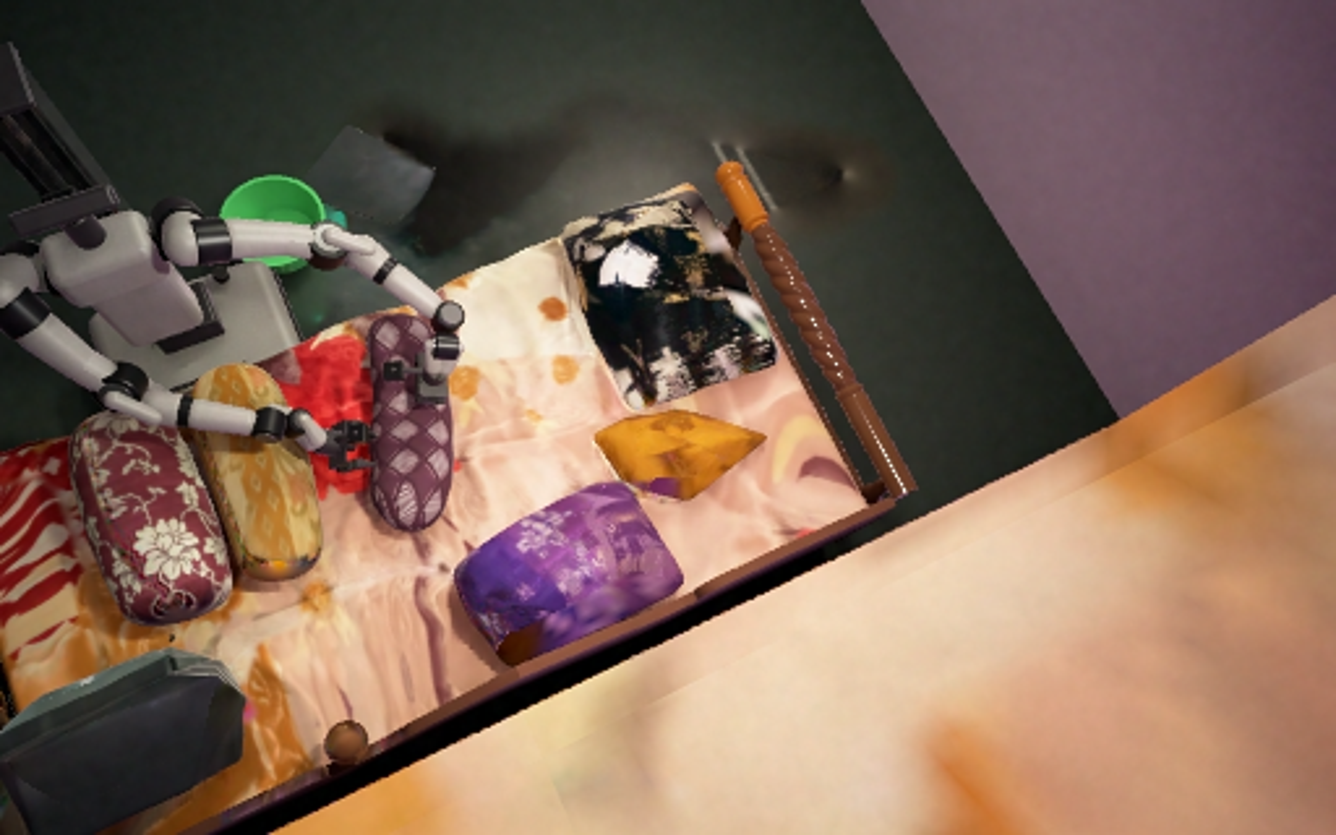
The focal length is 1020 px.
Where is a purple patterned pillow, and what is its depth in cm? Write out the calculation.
Location: (585, 536)
Edges: (469, 620), (654, 527)
Apparent span = sqrt((654 - 469)^2 + (620 - 527)^2) = 207 px
Actual span ≈ 45.6 cm
Distance from the camera = focal length * actual span / apparent span = 1020 * 45.6 / 207 = 224.7 cm
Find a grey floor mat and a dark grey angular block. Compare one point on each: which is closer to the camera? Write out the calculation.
Grey floor mat: pixel (366, 189), depth ≈ 306.0 cm
Dark grey angular block: pixel (113, 760), depth ≈ 187.5 cm
Comparison: 187.5 < 306.0
Closer: dark grey angular block
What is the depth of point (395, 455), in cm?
226.2
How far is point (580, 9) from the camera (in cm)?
336.0
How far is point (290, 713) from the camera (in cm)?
217.5
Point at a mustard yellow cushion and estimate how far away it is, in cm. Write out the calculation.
Location: (687, 465)
Edges: (595, 433), (730, 466)
Apparent span = sqrt((730 - 595)^2 + (466 - 433)^2) = 139 px
Actual span ≈ 33.0 cm
Distance from the camera = focal length * actual span / apparent span = 1020 * 33.0 / 139 = 242.2 cm
